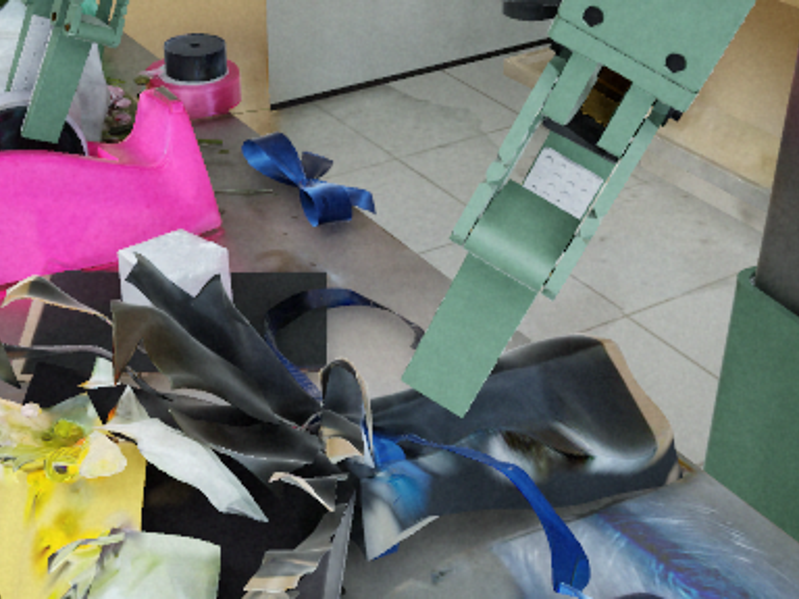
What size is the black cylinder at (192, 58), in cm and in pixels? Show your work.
Actual size ≈ 5.0 cm
Opposite edges: (164, 58), (226, 58)
Size in the image = 226 − 164 = 62 px
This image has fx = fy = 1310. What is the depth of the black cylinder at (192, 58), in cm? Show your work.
Distance from the camera = focal length × actual size ÷ size in the image = 1310 × 5.0 ÷ 62 = 105.6 cm
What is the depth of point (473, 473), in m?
0.626
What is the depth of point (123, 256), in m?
0.774
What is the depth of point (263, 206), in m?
0.936
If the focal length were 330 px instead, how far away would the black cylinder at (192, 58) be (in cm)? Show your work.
Distance from the camera = focal length × actual size ÷ size in the image = 330 × 5.0 ÷ 62 = 26.6 cm
